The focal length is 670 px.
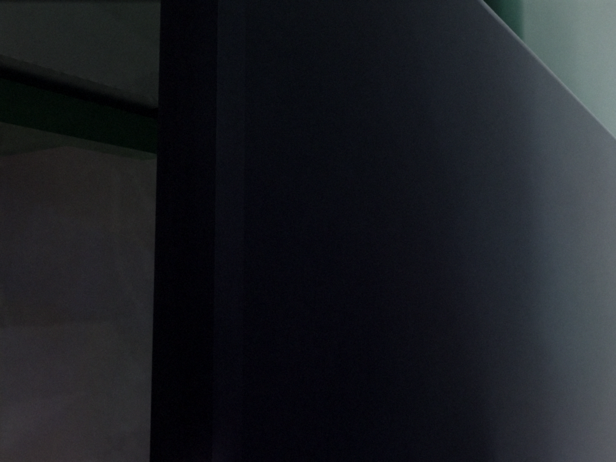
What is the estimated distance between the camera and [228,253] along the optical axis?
5.3 centimetres

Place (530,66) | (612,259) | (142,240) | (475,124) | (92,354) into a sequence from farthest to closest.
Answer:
(142,240) > (92,354) > (612,259) > (530,66) > (475,124)

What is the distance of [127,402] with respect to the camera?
38.05 inches

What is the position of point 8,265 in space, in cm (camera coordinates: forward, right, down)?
(82.0, -36.9, 4.2)

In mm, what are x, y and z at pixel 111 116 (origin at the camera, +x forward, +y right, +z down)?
(390, -115, -67)

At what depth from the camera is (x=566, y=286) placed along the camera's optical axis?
0.134 metres

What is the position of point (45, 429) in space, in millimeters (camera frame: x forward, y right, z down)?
(854, -336, 255)

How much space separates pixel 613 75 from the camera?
0.950 feet

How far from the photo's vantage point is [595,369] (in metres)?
0.149

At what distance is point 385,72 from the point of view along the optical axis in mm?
76

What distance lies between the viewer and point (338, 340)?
0.210ft

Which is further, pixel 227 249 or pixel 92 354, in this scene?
pixel 92 354

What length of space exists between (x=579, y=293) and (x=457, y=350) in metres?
0.067

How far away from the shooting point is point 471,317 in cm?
9.2

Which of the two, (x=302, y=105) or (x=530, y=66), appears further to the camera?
(x=530, y=66)

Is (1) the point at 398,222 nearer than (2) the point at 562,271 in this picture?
Yes

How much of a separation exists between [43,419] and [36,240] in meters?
0.229

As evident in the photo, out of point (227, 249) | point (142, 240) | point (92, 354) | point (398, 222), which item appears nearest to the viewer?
point (227, 249)

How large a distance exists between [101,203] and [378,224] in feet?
3.017

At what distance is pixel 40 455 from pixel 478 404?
877 mm

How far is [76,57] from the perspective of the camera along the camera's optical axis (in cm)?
35.5

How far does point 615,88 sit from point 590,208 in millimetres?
165

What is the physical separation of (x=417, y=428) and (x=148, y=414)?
0.989 meters
